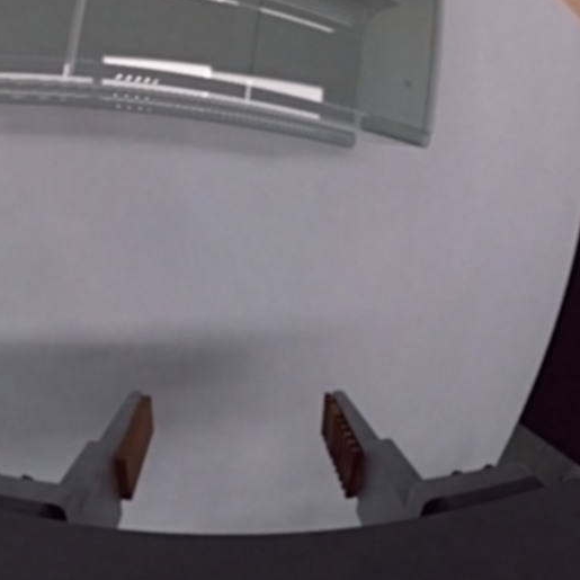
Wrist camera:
Operator: Tell me the sideways offset of the point at x=366, y=291 relative to the end effector. In m, please.
Robot: right 0.065 m
Operator: need the TCP aimed at the point at x=366, y=291, camera frame up or down?
Robot: up
Operator: Determine whether the point at x=493, y=53 is within 0.18 m of the end-effector fingertips. (yes/no)
Robot: no
Operator: which direction should the robot hand go, and how much, to face the point at x=171, y=299 straight on
In m, please.
Robot: left 0.026 m; up 0.030 m
Operator: Determine if the end effector, advanced 0.03 m along its pointing direction, would still be short of the point at x=366, y=291. (yes/no)
Robot: yes
Operator: Measured only along the gripper's pointing direction, how far away from the fingertips is the point at x=171, y=299? In m, please.
Robot: 0.042 m
